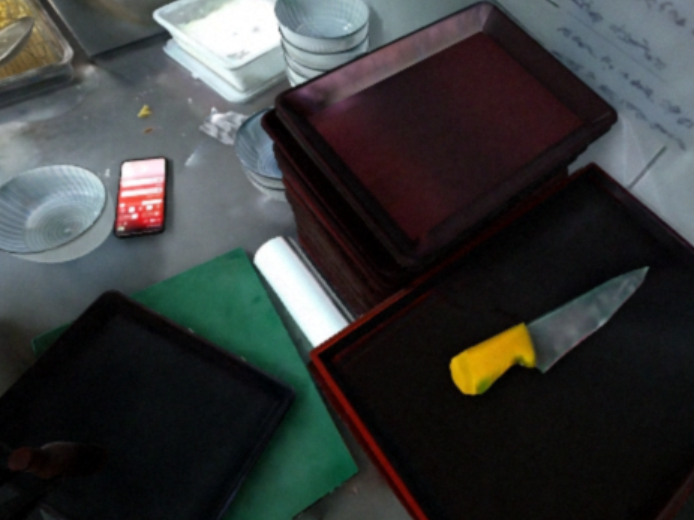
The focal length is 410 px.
Query: distance from camera to the ribbed bowl at (50, 231)?
Result: roughly 69.7 centimetres
Query: farther from camera: the white container at (240, 56) than pixel (517, 47)?
Result: yep
Query: Please tell me the depth of pixel (421, 318) as seen from the camera.
Result: roughly 41.2 centimetres
Query: What depth would a depth sensor at the camera report for the black tray at (162, 378)?
Result: roughly 59.9 centimetres
Query: How far away does pixel (481, 340) sit from the point where this was shot?
Result: roughly 39.6 centimetres
Query: What is the direct line distance between the ribbed bowl at (50, 231) and the white container at (240, 56)?
Result: roughly 46.2 centimetres
